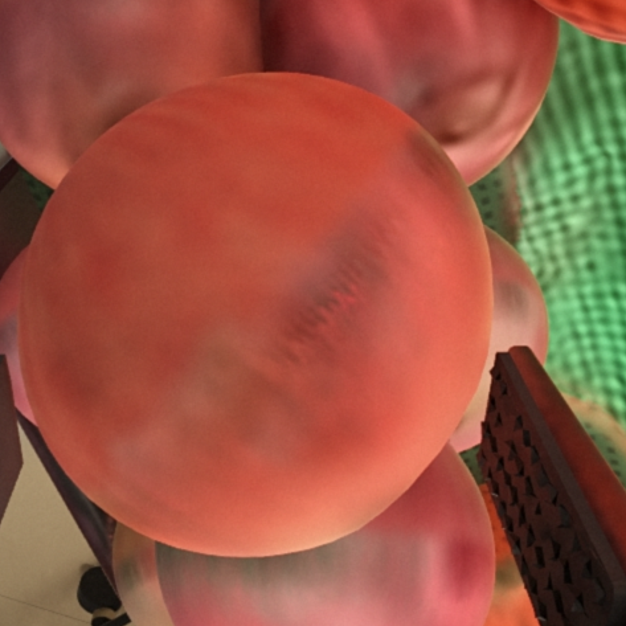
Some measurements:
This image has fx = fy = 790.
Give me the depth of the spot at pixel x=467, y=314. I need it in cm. 11.7
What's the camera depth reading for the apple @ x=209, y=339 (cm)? 10.1
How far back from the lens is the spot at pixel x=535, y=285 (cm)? 24.1
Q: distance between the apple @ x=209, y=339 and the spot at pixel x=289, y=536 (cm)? 3.5
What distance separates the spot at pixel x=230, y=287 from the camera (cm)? 10.1
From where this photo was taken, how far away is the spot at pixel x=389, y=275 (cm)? 10.6
